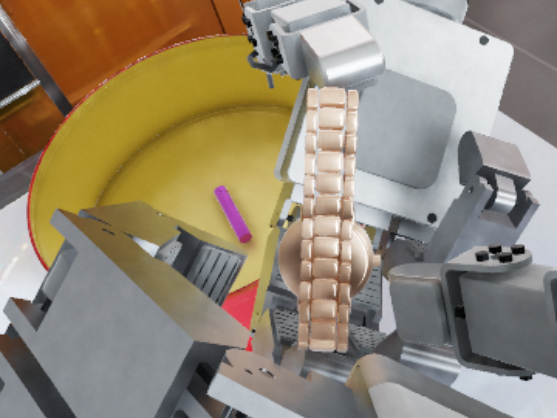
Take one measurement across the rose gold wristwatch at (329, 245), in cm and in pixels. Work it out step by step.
True span ≈ 8.5 cm
Endpoints: (329, 88), (329, 351)
Span in the image = 351 - 88 = 263 px
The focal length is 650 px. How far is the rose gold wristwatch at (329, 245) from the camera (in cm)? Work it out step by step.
Depth = focal length × true span / span in the image = 650 × 8.5 / 263 = 21.0 cm
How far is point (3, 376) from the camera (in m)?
0.130
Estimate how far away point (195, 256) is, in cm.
19.2
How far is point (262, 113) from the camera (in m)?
0.635
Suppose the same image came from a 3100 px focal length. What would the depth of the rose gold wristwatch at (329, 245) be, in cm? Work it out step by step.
Depth = focal length × true span / span in the image = 3100 × 8.5 / 263 = 100.2 cm
